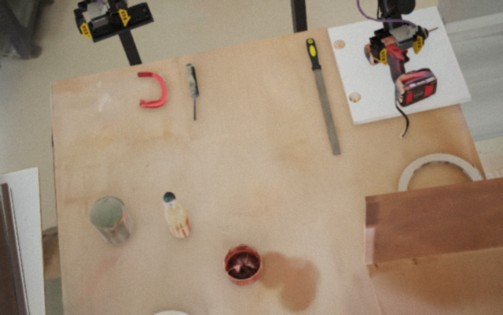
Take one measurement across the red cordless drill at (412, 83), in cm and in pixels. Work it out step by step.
True size ≈ 12.2 cm
Edge pixels: (394, 87), (436, 79)
Apparent size = √((436 − 394)² + (87 − 79)²) = 43 px
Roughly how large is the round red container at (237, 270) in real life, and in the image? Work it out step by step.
True size ≈ 11.3 cm
Edge pixels: (242, 244), (242, 285)
Apparent size = 285 − 244 = 41 px
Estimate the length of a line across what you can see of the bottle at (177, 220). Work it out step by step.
True size ≈ 5.4 cm
Edge pixels: (169, 224), (187, 217)
Apparent size = √((187 − 169)² + (224 − 217)²) = 19 px
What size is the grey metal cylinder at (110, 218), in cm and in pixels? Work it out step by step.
True size ≈ 14.1 cm
Edge pixels: (100, 198), (122, 242)
Apparent size = √((122 − 100)² + (242 − 198)²) = 49 px
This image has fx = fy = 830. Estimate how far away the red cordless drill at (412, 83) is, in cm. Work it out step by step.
Distance from the camera = focal length × true size ÷ apparent size = 830 × 12.2 ÷ 43 = 235.5 cm
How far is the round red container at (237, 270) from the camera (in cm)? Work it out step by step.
Distance from the camera = focal length × true size ÷ apparent size = 830 × 11.3 ÷ 41 = 228.8 cm
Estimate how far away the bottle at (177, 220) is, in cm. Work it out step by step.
Distance from the camera = focal length × true size ÷ apparent size = 830 × 5.4 ÷ 19 = 235.9 cm
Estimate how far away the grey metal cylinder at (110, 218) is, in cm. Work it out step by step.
Distance from the camera = focal length × true size ÷ apparent size = 830 × 14.1 ÷ 49 = 238.8 cm
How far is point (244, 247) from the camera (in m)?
2.280
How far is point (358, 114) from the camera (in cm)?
246.0
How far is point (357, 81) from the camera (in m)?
2.519
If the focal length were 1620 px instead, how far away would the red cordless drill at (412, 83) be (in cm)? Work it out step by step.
Distance from the camera = focal length × true size ÷ apparent size = 1620 × 12.2 ÷ 43 = 459.6 cm
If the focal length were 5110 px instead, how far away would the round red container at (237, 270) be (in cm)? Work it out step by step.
Distance from the camera = focal length × true size ÷ apparent size = 5110 × 11.3 ÷ 41 = 1408.4 cm
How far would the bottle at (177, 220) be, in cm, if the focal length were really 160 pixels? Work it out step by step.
Distance from the camera = focal length × true size ÷ apparent size = 160 × 5.4 ÷ 19 = 45.5 cm
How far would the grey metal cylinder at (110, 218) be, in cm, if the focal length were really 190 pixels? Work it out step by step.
Distance from the camera = focal length × true size ÷ apparent size = 190 × 14.1 ÷ 49 = 54.7 cm
